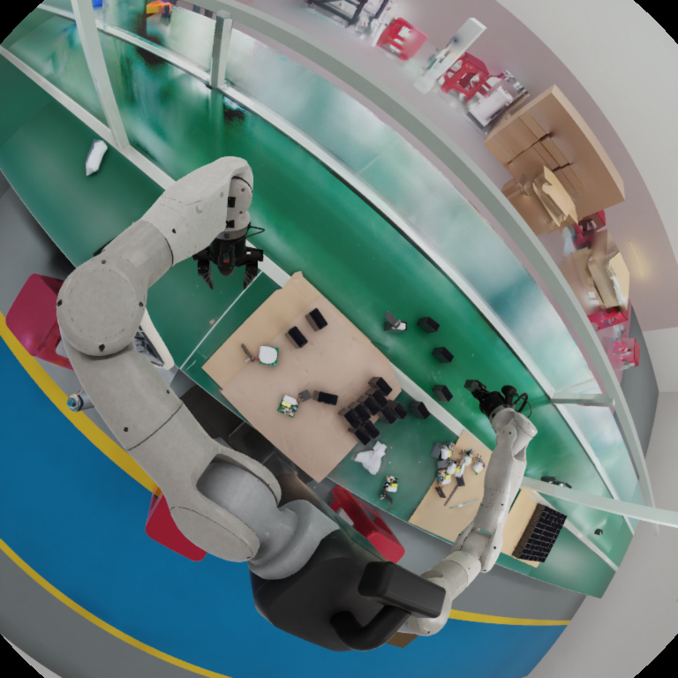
dist the cardboard sheet seen at (259,391) to pixel (213,227):
19 in.
depth to the cardboard sheet seen at (259,391):
31 in.
distance camera to pixel (106,313):
10 in.
